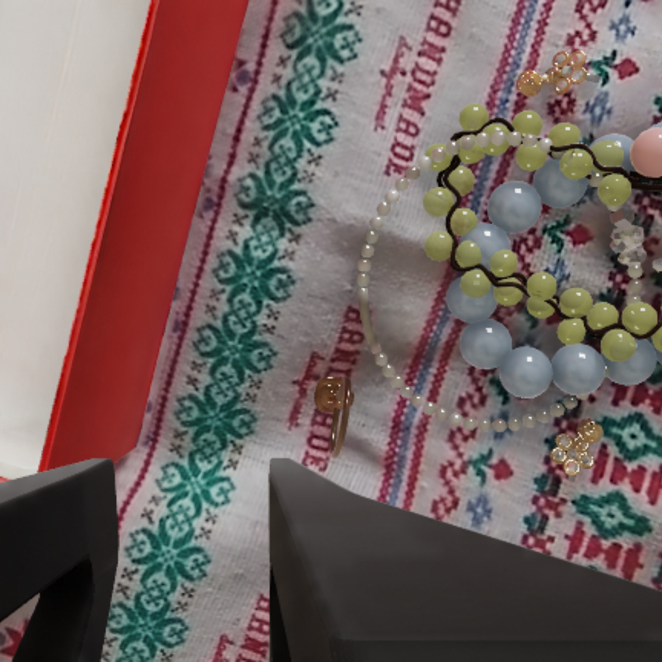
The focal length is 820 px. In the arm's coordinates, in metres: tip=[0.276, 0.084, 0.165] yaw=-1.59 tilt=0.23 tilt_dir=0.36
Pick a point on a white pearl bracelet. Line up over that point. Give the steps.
White pearl bracelet: at (379, 357)
Going straight down, the gripper lands at: (262, 389)
Error right in the image ≈ 0.027 m
Error up in the image ≈ 0.009 m
Image right, in the arm's axes = (cos(yaw), sin(yaw)) = (cos(-1.59), sin(-1.59)) = (-0.019, -1.000)
Image up, in the arm's axes = (-sin(yaw), cos(yaw)) = (1.000, -0.019)
Move = error right × image right + error up × image up = 0.027 × (-0.019, -1.000) + 0.009 × (1.000, -0.019) = (0.008, -0.027) m
Goal = tip + move = (0.276, 0.084) + (0.008, -0.027) = (0.284, 0.057) m
Distance to move = √(0.008² + (-0.027)²) = 0.028 m
Lined up already (within 0.02 m)? 0.028 ≥ 0.02, so no
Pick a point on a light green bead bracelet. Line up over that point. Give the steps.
Light green bead bracelet: at (648, 166)
Going straight down, the gripper lands at: (262, 389)
Error right in the image ≈ 0.079 m
Error up in the image ≈ 0.050 m
Image right, in the arm's axes = (cos(yaw), sin(yaw)) = (cos(-1.59), sin(-1.59)) = (-0.019, -1.000)
Image up, in the arm's axes = (-sin(yaw), cos(yaw)) = (1.000, -0.019)
Move = error right × image right + error up × image up = 0.079 × (-0.019, -1.000) + 0.050 × (1.000, -0.019) = (0.048, -0.080) m
Goal = tip + move = (0.276, 0.084) + (0.048, -0.080) = (0.324, 0.004) m
Distance to move = √(0.048² + (-0.080)²) = 0.093 m
Lined up already (within 0.02 m)? 0.093 ≥ 0.02, so no
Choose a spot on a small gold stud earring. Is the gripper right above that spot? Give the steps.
Small gold stud earring: at (530, 78)
Going straight down, the gripper lands at: (262, 389)
Error right in the image ≈ 0.059 m
Error up in the image ≈ 0.069 m
Image right, in the arm's axes = (cos(yaw), sin(yaw)) = (cos(-1.59), sin(-1.59)) = (-0.019, -1.000)
Image up, in the arm's axes = (-sin(yaw), cos(yaw)) = (1.000, -0.019)
Move = error right × image right + error up × image up = 0.059 × (-0.019, -1.000) + 0.069 × (1.000, -0.019) = (0.068, -0.060) m
Goal = tip + move = (0.276, 0.084) + (0.068, -0.060) = (0.344, 0.024) m
Distance to move = √(0.068² + (-0.060)²) = 0.091 m
Lined up (within 0.02 m)? 0.091 ≥ 0.02, so no
